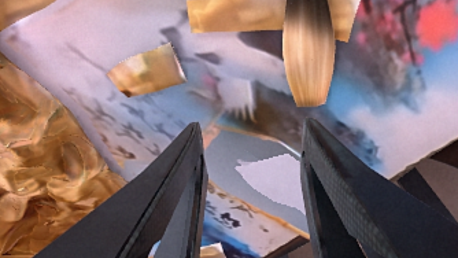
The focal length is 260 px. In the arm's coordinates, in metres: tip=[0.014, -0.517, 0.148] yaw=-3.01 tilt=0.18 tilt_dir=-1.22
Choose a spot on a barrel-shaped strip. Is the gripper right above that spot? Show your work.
Barrel-shaped strip: pixel (318, 55)
Spot straight below the gripper: (252, 58)
Offset right in the image: about 0.043 m
Offset up in the image: about 0.003 m
Image right, in the arm's axes = (cos(yaw), sin(yaw)) = (cos(-3.01), sin(-3.01)) = (-0.991, -0.131)
Image up, in the arm's axes = (-sin(yaw), cos(yaw)) = (0.131, -0.991)
Move = offset right * image right + offset up * image up = 0.043 * (-0.991, -0.131) + 0.003 * (0.131, -0.991) = (-0.042, -0.009) m
Goal = tip + move = (0.014, -0.517) + (-0.042, -0.009) = (-0.028, -0.526) m
Distance to move = sqrt((-0.042)^2 + (-0.009)^2) = 0.043 m
Lined up (within 0.02 m)? 0.043 >= 0.02, so no
